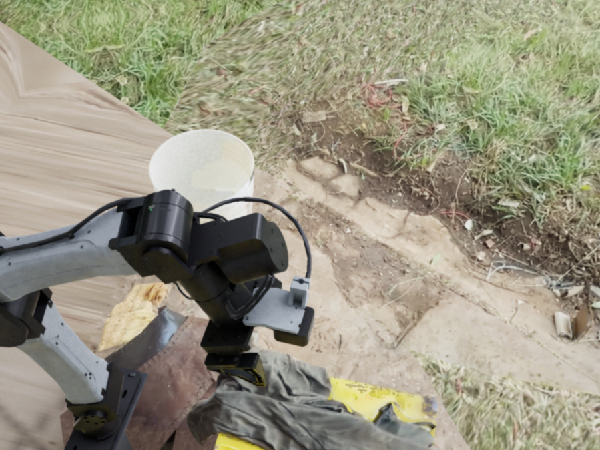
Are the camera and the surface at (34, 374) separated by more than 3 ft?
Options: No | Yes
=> Yes
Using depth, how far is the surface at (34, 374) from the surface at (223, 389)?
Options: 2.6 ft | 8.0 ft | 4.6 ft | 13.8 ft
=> 2.6 ft
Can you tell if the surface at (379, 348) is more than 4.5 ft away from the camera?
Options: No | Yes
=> Yes
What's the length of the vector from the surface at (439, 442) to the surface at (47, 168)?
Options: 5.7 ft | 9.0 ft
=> 5.7 ft
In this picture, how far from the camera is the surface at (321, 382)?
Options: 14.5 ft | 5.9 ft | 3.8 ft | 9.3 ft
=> 3.8 ft
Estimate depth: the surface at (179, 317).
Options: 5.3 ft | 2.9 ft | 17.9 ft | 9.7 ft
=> 5.3 ft
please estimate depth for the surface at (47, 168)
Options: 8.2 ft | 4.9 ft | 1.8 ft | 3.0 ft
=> 8.2 ft
